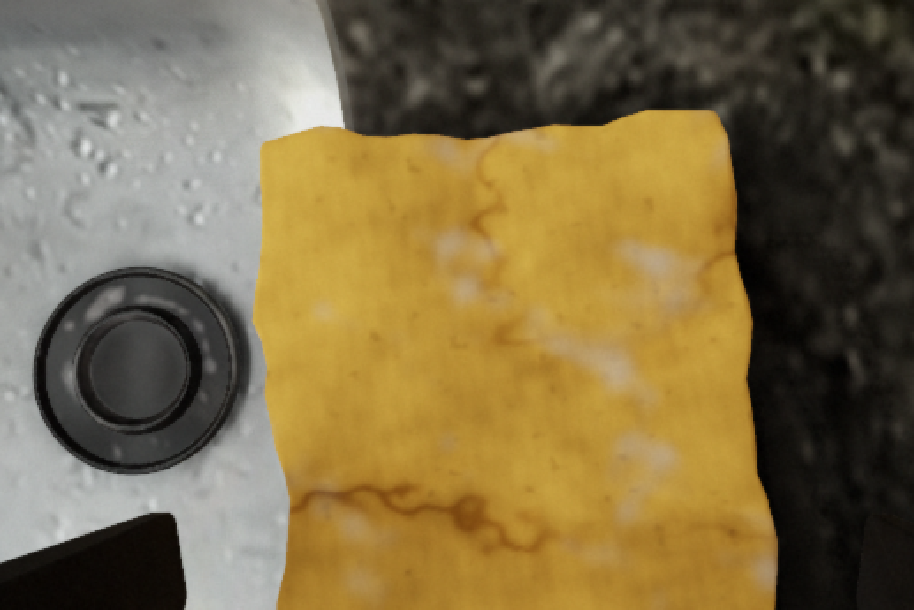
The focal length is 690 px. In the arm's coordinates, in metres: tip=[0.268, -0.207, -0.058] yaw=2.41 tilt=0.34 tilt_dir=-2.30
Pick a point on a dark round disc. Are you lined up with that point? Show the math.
Dark round disc: pixel (98, 375)
Where the gripper would land: (523, 536)
Gap right in the picture ≈ -0.156 m
Gap up in the picture ≈ 0.012 m
Picture right, in the arm's axes = (cos(yaw), sin(yaw)) = (cos(2.41), sin(2.41)) = (-0.744, 0.668)
Picture up, in the arm's axes = (-sin(yaw), cos(yaw)) = (-0.668, -0.744)
Move = gap right · picture right + gap up · picture up = -0.156 · (-0.744, 0.668) + 0.012 · (-0.668, -0.744) = (0.108, -0.113) m
Target = tip + move = (0.268, -0.207) + (0.108, -0.113) = (0.376, -0.320) m
Length of the move = √(0.108² + (-0.113)²) = 0.156 m
Lined up (within 0.02 m)? 0.156 ≥ 0.02, so no
